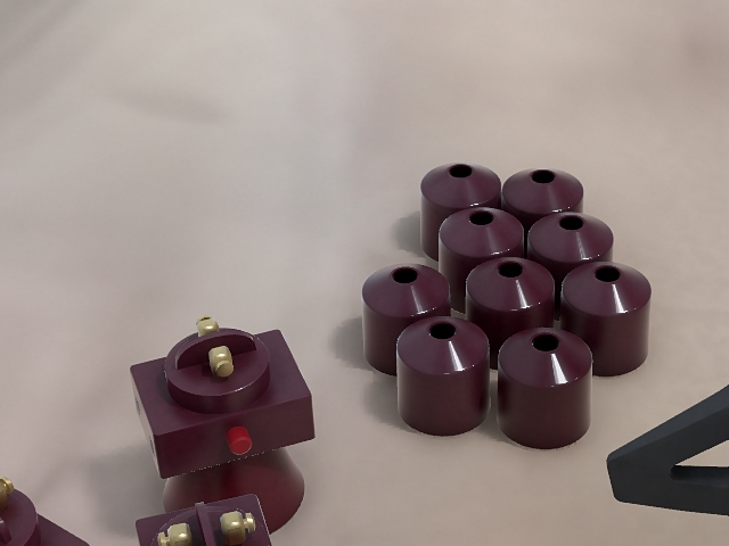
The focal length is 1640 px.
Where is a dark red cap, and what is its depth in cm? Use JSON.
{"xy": [606, 325], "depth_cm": 53.2}
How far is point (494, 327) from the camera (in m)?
0.539
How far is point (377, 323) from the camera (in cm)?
54.0
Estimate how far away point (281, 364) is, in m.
0.486
